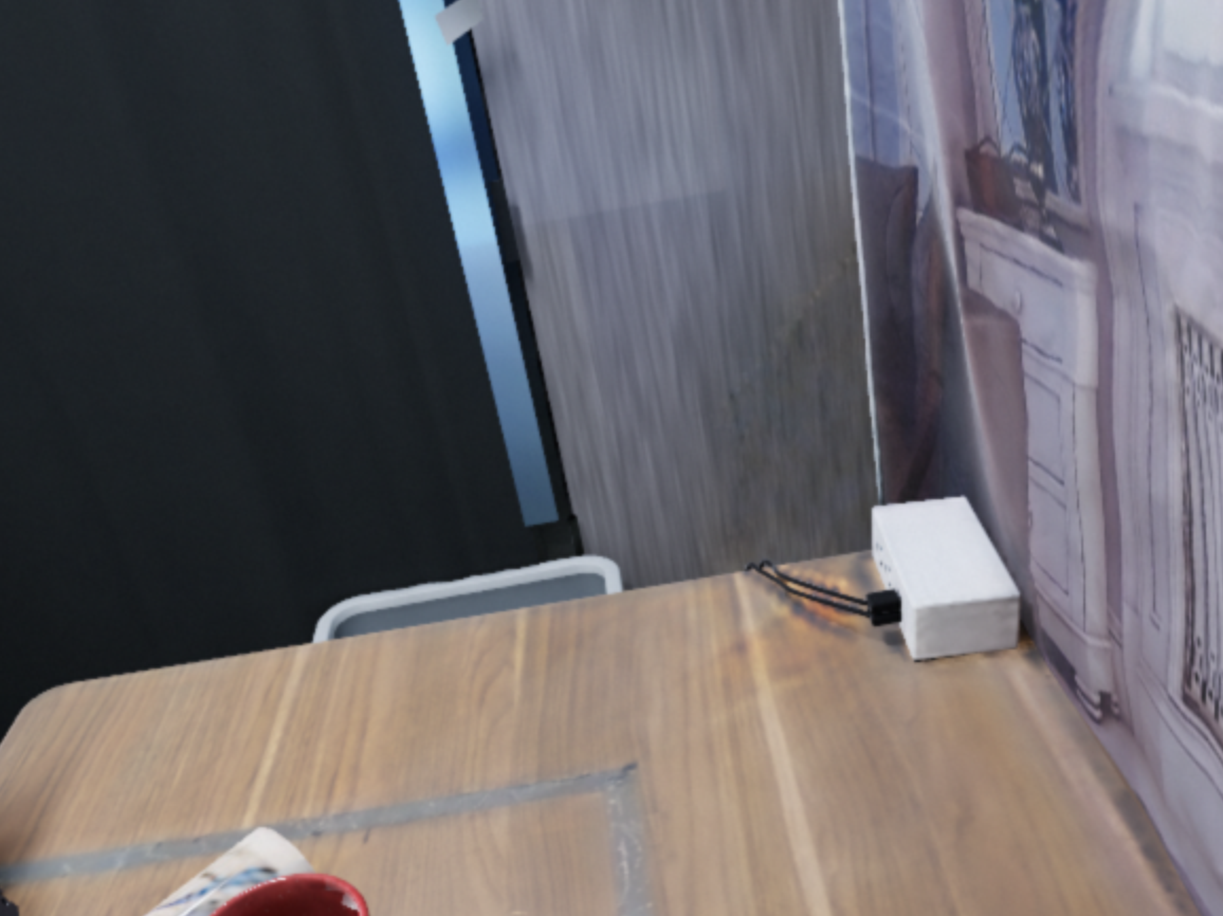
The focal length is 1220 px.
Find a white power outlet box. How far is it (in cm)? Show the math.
Pixel: (955, 557)
Endpoints: (884, 585), (1007, 569)
Span in pixels = √((1007 - 884)² + (585 - 569)²) = 124 px
Physical span ≈ 8.8 cm
Depth = focal length × physical span / span in pixels = 1220 × 8.8 / 124 = 86.6 cm
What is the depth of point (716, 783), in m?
0.743
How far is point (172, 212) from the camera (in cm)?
184.0
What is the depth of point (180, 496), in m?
2.105
